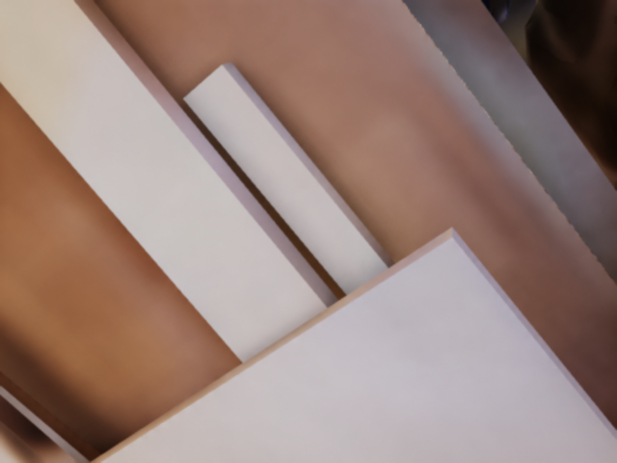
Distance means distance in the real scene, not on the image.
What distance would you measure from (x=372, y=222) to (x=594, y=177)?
0.475 ft

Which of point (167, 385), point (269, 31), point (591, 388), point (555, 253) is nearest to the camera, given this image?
point (269, 31)

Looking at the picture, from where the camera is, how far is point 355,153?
0.30 metres

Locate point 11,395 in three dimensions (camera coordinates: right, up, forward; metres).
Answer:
(-0.270, -0.149, 0.470)

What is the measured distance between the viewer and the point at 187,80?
30.3 centimetres

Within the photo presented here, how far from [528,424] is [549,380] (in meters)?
0.03

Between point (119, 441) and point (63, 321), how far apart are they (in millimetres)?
138

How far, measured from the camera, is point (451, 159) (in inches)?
11.52

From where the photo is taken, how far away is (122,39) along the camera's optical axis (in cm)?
28.6

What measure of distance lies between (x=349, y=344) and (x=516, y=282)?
116 millimetres

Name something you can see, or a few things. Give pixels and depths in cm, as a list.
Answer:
- long white board (171, 205): 30.1 cm
- short white board strip (220, 103): 29.0 cm

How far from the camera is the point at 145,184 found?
0.30 m

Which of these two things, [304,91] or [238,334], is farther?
[238,334]

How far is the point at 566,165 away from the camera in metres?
0.33

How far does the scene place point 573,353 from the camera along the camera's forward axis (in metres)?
0.34

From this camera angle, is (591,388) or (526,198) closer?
(526,198)

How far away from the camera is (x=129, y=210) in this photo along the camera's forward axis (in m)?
0.31

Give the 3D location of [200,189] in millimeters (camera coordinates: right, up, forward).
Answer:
(-61, 24, 292)
